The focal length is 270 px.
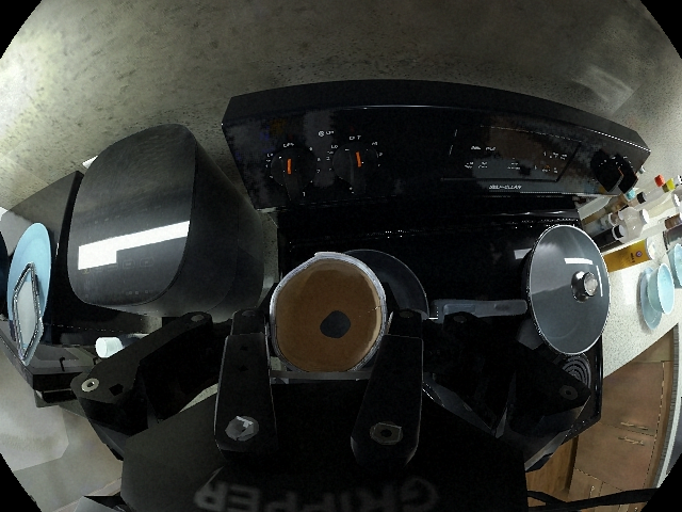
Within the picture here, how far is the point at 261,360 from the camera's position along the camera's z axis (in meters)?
0.060

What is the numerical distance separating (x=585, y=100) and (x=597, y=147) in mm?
128

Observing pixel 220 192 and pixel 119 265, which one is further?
pixel 220 192

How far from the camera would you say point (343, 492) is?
0.107 feet

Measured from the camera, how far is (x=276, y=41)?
0.797 ft

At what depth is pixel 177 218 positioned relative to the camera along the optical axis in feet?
0.879

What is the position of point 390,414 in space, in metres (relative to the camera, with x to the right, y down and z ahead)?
(0.009, 0.029, 0.044)

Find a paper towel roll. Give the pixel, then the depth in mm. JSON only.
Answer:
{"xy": [296, 321], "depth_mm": 147}

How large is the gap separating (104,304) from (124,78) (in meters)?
0.300

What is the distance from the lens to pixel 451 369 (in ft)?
0.284

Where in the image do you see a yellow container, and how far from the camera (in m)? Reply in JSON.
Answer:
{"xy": [623, 255], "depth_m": 0.454}

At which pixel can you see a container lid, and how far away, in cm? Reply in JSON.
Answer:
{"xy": [36, 289], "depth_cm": 24.1}

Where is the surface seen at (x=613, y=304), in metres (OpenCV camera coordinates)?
(0.816, 0.145, 0.510)

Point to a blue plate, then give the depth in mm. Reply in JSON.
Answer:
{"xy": [38, 242], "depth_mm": 278}

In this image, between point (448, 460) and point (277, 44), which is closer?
point (448, 460)

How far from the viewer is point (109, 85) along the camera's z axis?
0.728 feet

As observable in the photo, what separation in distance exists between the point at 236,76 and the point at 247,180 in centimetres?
14.8

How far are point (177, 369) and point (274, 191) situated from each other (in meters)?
0.287

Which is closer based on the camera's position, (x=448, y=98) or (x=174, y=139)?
(x=448, y=98)

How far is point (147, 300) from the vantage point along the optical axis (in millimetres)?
250

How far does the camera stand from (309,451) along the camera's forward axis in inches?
1.61
